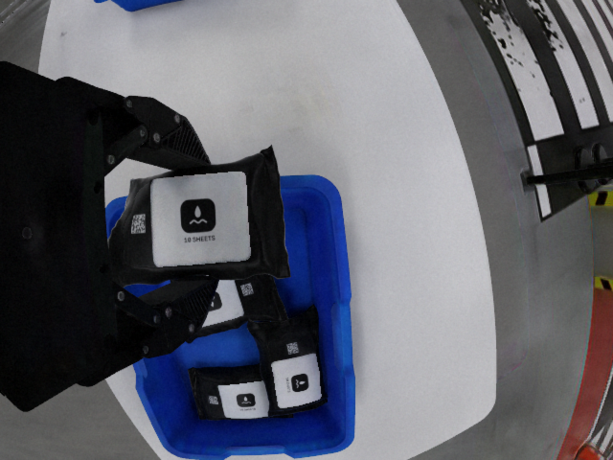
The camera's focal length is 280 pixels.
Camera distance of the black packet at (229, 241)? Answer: 6.5 in from the camera.
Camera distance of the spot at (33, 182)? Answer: 1.7 in from the camera.
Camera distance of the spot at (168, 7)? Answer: 11.3 in from the camera.
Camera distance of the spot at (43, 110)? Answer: 1.7 in from the camera.
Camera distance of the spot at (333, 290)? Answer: 10.3 in from the camera.
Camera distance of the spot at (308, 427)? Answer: 11.5 in from the camera.
